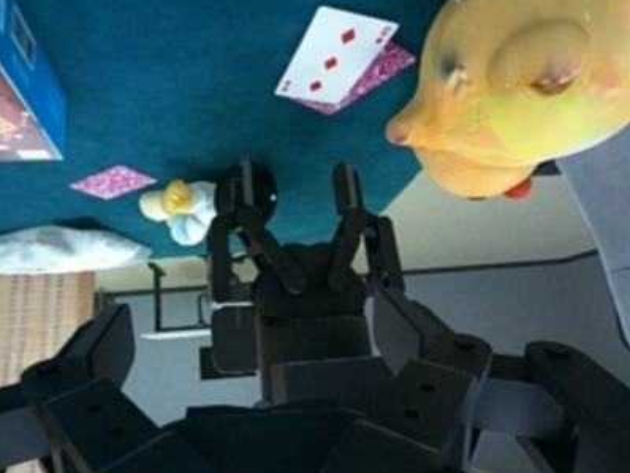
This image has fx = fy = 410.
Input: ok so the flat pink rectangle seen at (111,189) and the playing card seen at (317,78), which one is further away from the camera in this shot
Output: flat pink rectangle
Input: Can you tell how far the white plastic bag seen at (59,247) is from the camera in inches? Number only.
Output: 21.4
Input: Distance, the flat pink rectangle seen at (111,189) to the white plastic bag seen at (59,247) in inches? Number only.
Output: 6.6
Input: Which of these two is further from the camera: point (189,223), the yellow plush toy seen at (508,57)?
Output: point (189,223)
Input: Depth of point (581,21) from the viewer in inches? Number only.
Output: 7.8
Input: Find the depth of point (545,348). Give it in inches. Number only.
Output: 4.1
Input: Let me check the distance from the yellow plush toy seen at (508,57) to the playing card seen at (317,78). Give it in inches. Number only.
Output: 6.2
